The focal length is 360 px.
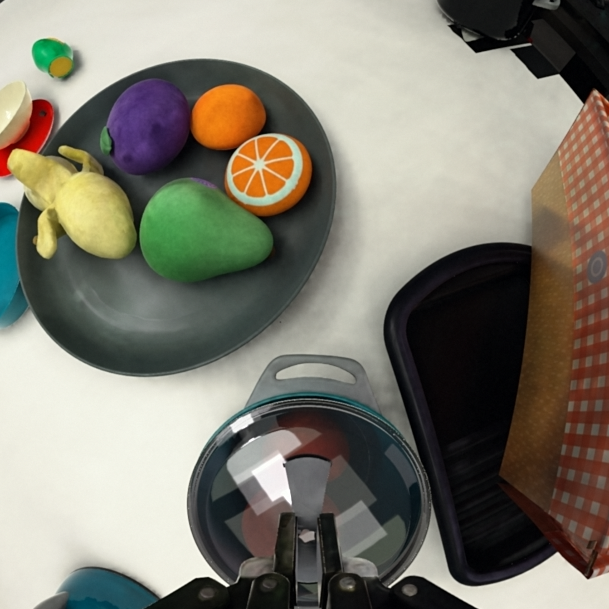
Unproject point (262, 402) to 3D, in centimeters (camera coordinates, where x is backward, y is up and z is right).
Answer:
(-15.8, -4.4, -1.9)

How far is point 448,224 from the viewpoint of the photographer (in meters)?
0.257

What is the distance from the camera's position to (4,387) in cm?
23.5

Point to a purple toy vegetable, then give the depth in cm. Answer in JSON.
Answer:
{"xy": [139, 116], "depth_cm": 19.8}

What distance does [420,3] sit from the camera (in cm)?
30.0

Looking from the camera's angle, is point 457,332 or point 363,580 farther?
point 457,332

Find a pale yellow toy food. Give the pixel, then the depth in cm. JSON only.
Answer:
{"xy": [71, 203], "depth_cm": 19.2}

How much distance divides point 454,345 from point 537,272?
79 millimetres

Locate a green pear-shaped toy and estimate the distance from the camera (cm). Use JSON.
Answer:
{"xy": [178, 232], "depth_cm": 18.7}

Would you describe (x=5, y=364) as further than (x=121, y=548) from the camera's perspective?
Yes

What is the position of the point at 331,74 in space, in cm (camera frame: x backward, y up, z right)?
(-27.8, 20.7, 2.4)

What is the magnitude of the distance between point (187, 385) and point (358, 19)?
384mm

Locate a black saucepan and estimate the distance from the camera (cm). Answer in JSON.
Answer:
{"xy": [469, 0], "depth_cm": 24.3}

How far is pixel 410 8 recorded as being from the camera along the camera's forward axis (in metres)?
0.297

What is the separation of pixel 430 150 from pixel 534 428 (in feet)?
0.730

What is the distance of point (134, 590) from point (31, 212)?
318mm

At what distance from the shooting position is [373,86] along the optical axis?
0.907 ft

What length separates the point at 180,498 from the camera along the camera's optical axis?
226 millimetres

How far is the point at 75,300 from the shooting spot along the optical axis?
0.239m

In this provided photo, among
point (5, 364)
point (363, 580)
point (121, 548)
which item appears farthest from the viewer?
point (5, 364)

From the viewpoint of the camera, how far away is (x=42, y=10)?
31.1cm
